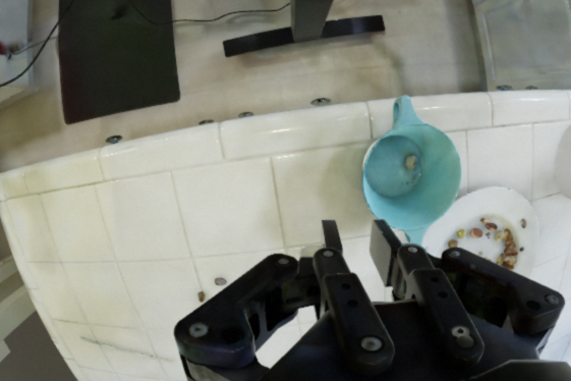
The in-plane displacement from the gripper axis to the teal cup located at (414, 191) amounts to 96 mm right and 15 mm down.
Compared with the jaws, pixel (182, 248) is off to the left.
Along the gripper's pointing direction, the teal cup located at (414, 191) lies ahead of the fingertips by 143 mm.
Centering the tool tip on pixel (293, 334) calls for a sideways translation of 34 mm left.
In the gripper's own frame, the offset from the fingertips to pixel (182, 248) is 164 mm left, 88 mm down and 148 mm forward.
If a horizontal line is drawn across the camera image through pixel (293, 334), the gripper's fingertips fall above it.
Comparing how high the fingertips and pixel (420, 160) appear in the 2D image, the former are lower.
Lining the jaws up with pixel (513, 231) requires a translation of 250 mm right and 72 mm down.
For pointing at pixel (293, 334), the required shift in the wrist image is down.
